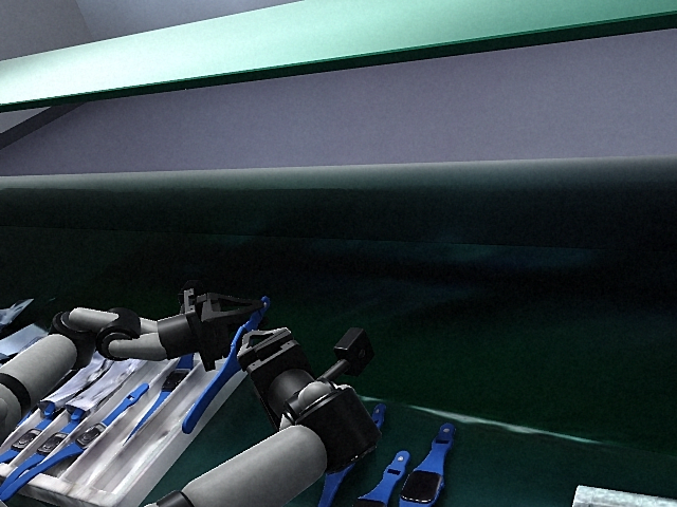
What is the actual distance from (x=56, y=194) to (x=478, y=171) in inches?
54.07

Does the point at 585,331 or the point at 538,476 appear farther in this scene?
the point at 585,331

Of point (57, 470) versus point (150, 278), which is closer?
point (57, 470)

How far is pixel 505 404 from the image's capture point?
3.040ft

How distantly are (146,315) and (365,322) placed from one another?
478mm

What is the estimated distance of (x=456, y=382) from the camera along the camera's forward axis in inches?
38.87

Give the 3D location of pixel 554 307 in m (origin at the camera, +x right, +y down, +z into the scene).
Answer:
(0.313, 0.079, 1.064)

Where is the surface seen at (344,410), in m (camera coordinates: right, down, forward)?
(0.005, 0.140, 0.655)

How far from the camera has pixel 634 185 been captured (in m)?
1.292

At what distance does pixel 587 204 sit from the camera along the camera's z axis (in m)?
1.282

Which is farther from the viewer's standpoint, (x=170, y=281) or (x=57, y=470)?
(x=170, y=281)

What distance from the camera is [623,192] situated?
128.1 centimetres

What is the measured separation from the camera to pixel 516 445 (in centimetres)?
86.0

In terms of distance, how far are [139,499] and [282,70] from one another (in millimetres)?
581

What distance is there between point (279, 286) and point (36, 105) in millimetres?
516

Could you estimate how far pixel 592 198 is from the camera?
4.251 feet

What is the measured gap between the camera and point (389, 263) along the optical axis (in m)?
1.312
